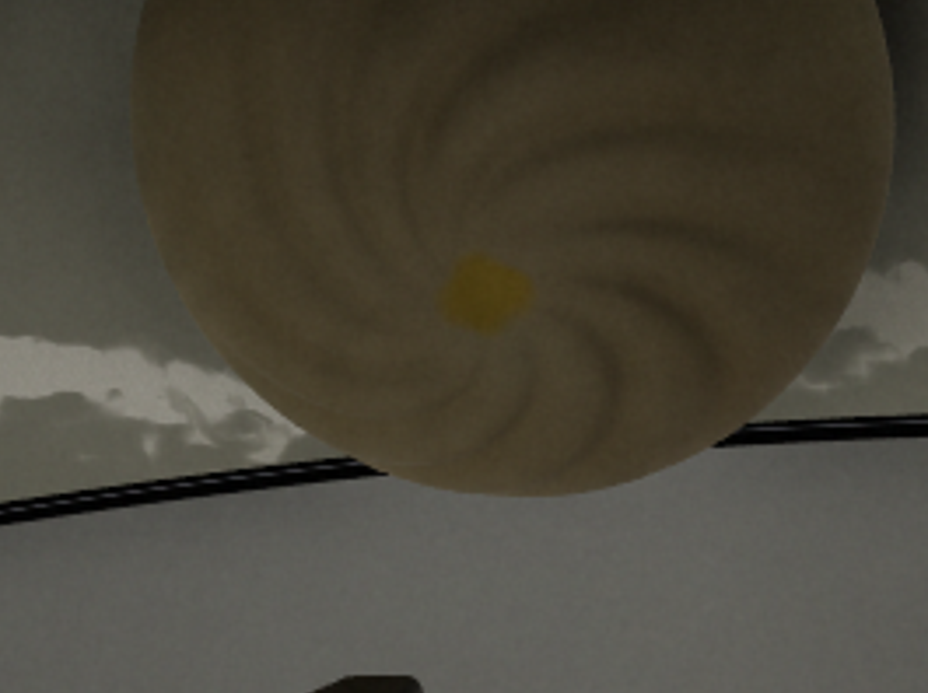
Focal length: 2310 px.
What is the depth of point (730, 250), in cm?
17.0
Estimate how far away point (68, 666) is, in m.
0.271
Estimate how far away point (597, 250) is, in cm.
16.6
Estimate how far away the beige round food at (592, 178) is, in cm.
17.8
